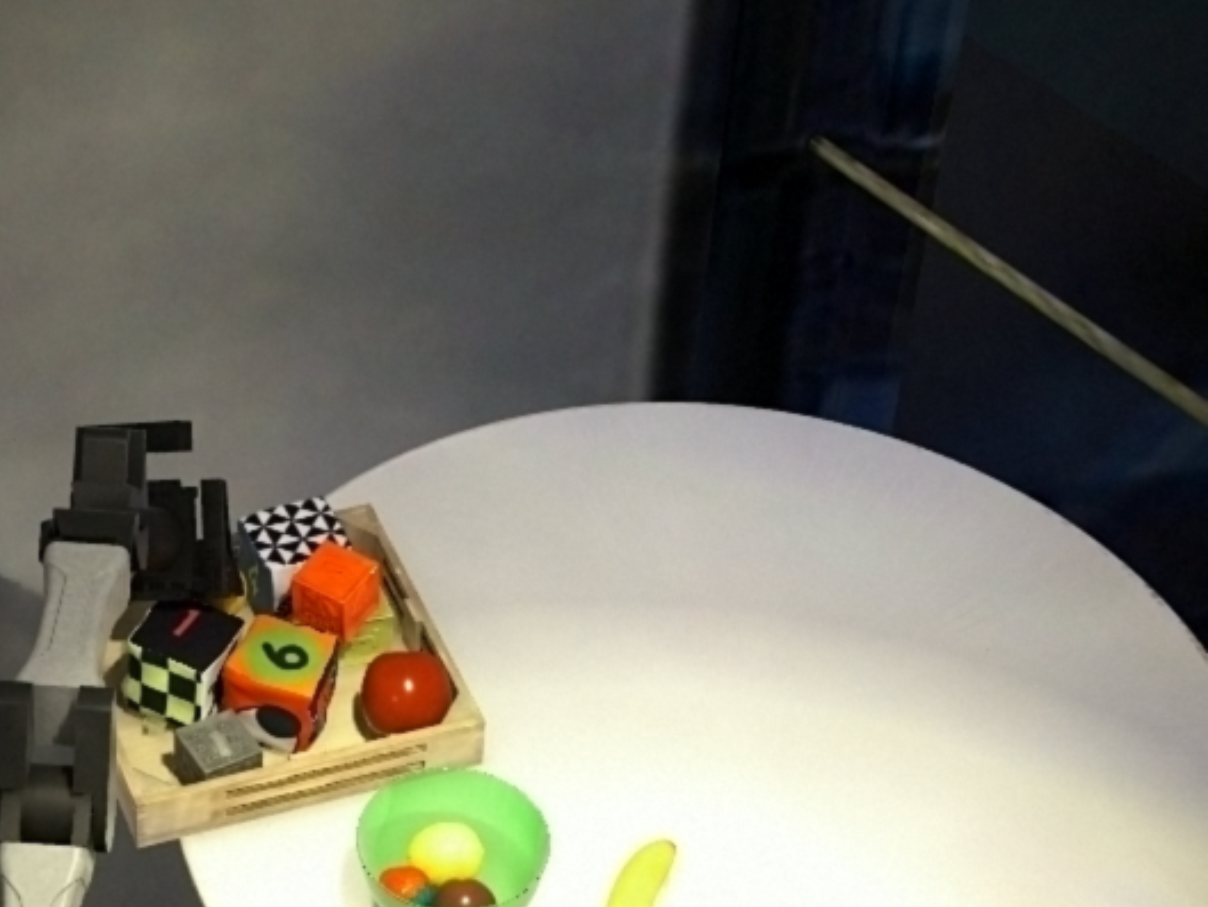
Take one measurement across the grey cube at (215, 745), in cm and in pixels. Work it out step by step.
True size: about 7.0 cm
Edges: (173, 756), (253, 736)
Apparent size = sqrt((253 - 173)^2 + (756 - 736)^2) = 82 px
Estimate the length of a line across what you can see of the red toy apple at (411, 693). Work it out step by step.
True size: about 7.5 cm
Edges: (361, 693), (452, 693)
Apparent size = 452 - 361 = 91 px
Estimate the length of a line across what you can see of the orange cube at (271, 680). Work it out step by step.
True size: about 9.4 cm
Edges: (224, 668), (330, 696)
Apparent size = sqrt((330 - 224)^2 + (696 - 668)^2) = 110 px
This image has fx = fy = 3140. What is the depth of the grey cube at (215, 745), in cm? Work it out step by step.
Distance from the camera = focal length * true size / apparent size = 3140 * 7.0 / 82 = 268.0 cm
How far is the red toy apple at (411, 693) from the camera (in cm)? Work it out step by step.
Distance from the camera = focal length * true size / apparent size = 3140 * 7.5 / 91 = 258.8 cm
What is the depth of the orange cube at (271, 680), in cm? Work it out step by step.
Distance from the camera = focal length * true size / apparent size = 3140 * 9.4 / 110 = 268.3 cm
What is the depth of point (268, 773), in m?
2.544
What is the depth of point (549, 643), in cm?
273.8
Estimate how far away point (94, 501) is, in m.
2.504
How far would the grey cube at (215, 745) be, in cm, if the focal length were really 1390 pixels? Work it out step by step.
Distance from the camera = focal length * true size / apparent size = 1390 * 7.0 / 82 = 118.7 cm
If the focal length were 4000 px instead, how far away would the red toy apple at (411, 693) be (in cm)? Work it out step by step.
Distance from the camera = focal length * true size / apparent size = 4000 * 7.5 / 91 = 329.7 cm
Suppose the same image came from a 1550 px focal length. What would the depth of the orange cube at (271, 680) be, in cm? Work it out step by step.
Distance from the camera = focal length * true size / apparent size = 1550 * 9.4 / 110 = 132.5 cm
